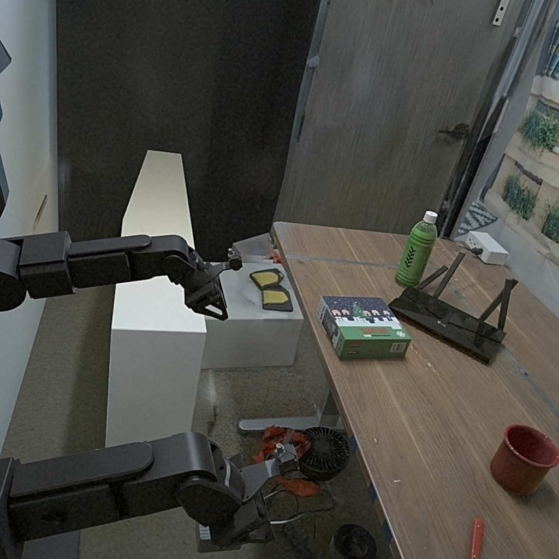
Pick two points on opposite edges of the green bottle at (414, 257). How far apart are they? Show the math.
Actual size ~ 18.2 cm
Opposite edges: (403, 286), (428, 223)
Apparent size = sqrt((428 - 403)**2 + (286 - 223)**2) = 68 px
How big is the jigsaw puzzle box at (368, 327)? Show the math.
Actual size ~ 17.5 cm
Opposite edges: (322, 327), (403, 327)
Apparent size = 403 - 322 = 81 px
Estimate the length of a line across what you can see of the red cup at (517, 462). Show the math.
Actual size ~ 11.5 cm
Opposite edges: (500, 484), (542, 433)
Apparent size = sqrt((542 - 500)**2 + (484 - 433)**2) = 66 px
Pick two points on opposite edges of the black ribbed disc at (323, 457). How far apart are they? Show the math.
Actual size ~ 20.6 cm
Opposite edges: (322, 481), (326, 427)
Apparent size = sqrt((326 - 322)**2 + (481 - 427)**2) = 54 px
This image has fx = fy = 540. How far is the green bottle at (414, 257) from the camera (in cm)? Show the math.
Distance from the camera = focal length * actual size / apparent size = 540 * 18.2 / 68 = 144.5 cm
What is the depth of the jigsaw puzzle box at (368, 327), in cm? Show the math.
Distance from the camera = focal length * actual size / apparent size = 540 * 17.5 / 81 = 116.7 cm
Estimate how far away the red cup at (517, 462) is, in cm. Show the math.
Distance from the camera = focal length * actual size / apparent size = 540 * 11.5 / 66 = 94.1 cm
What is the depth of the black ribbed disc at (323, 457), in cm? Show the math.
Distance from the camera = focal length * actual size / apparent size = 540 * 20.6 / 54 = 206.0 cm
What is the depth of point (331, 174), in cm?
292.2
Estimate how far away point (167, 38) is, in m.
2.369
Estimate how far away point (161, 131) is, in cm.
258.1
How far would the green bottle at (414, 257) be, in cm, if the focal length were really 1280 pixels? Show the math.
Distance from the camera = focal length * actual size / apparent size = 1280 * 18.2 / 68 = 342.6 cm
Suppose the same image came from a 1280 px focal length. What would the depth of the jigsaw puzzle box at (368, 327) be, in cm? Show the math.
Distance from the camera = focal length * actual size / apparent size = 1280 * 17.5 / 81 = 276.5 cm
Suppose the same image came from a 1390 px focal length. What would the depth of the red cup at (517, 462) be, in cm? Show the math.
Distance from the camera = focal length * actual size / apparent size = 1390 * 11.5 / 66 = 242.2 cm
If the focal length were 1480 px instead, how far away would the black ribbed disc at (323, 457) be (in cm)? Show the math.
Distance from the camera = focal length * actual size / apparent size = 1480 * 20.6 / 54 = 564.6 cm
